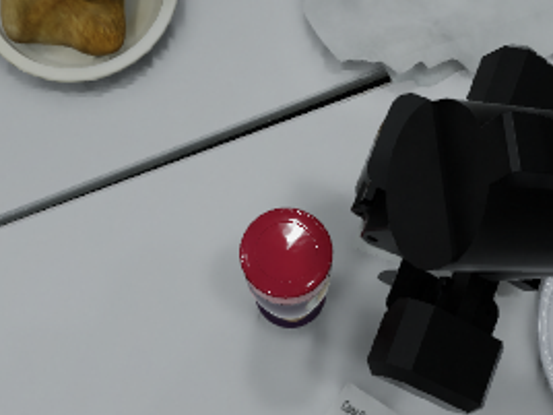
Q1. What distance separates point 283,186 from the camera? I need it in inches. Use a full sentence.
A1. Point 283,186 has a depth from the camera of 20.6 in.

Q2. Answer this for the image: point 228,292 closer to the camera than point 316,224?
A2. No.

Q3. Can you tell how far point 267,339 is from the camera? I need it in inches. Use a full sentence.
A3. Measured from the camera, point 267,339 is 19.3 in away.

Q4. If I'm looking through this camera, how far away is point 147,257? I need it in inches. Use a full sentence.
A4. Point 147,257 has a depth from the camera of 20.1 in.

